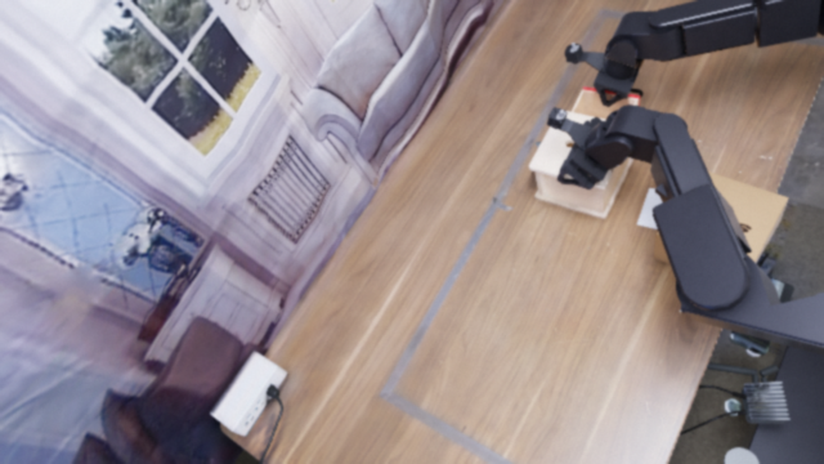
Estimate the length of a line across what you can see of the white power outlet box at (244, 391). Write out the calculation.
Actual size ≈ 8.1 cm
Endpoints: (231, 382), (266, 406)
Apparent size = √((266 - 231)² + (406 - 382)²) = 42 px
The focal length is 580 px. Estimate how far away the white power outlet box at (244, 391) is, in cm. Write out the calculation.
Distance from the camera = focal length × actual size / apparent size = 580 × 8.1 / 42 = 111.9 cm
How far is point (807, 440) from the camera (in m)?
1.376
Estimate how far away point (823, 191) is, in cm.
182.8
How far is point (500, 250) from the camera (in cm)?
115.6
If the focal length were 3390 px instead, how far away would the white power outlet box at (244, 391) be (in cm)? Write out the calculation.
Distance from the camera = focal length × actual size / apparent size = 3390 × 8.1 / 42 = 653.8 cm
